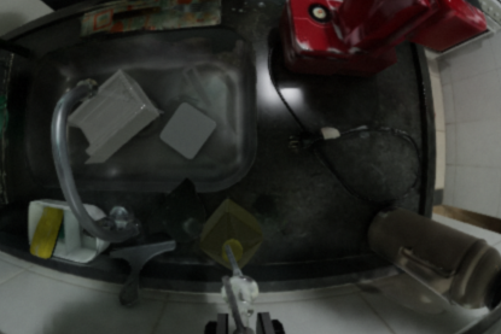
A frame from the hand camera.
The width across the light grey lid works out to 0.100 m.
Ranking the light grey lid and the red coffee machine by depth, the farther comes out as the light grey lid.
